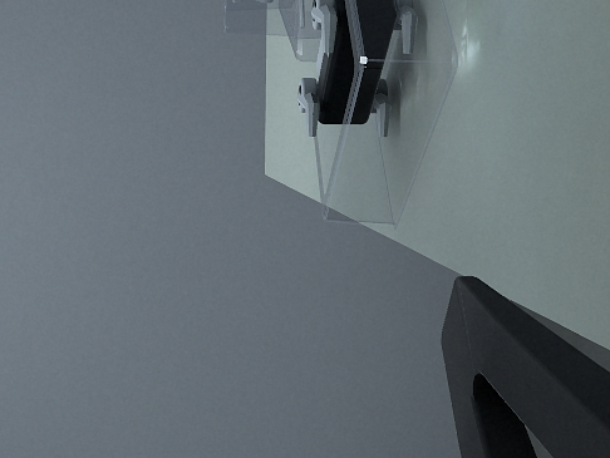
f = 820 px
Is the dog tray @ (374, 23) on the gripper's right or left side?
right
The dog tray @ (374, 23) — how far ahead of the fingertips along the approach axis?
0.332 meters
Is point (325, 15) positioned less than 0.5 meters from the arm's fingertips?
yes
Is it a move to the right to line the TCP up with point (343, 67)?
yes
